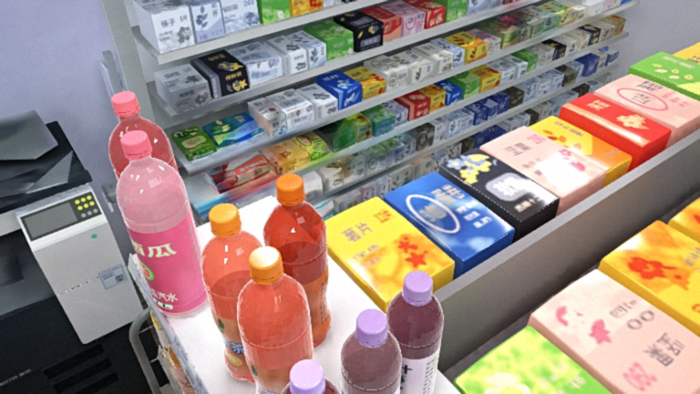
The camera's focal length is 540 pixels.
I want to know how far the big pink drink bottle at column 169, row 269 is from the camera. about 70.7 cm
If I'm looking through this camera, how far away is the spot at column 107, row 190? about 178.0 cm
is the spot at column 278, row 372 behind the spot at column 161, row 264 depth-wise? no
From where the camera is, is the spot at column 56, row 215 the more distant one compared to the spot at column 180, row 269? yes
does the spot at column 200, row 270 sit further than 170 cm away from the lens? no
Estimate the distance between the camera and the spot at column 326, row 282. about 67.4 cm
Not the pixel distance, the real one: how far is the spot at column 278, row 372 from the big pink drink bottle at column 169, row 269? about 23.7 cm
